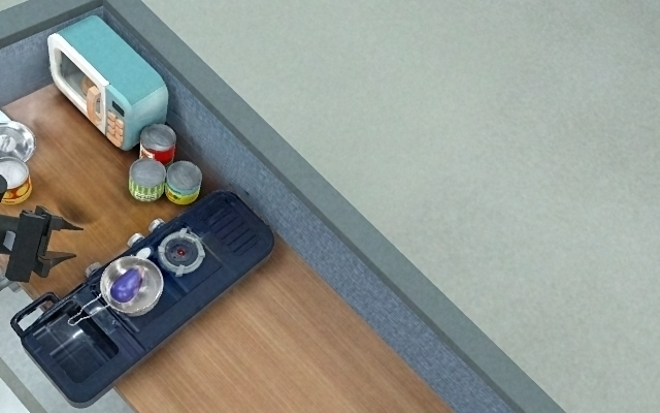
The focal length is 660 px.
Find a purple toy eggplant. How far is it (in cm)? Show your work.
Pixel: (130, 282)
Edges: (113, 300), (144, 269)
Size in pixels = sqrt((144 - 113)^2 + (300 - 269)^2) = 44 px
Real size ≈ 6.9 cm
Distance from the camera = focal length * real size / size in pixels = 660 * 6.9 / 44 = 103.5 cm
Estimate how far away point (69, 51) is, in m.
1.153
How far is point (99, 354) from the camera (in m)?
1.050
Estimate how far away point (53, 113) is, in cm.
125.8
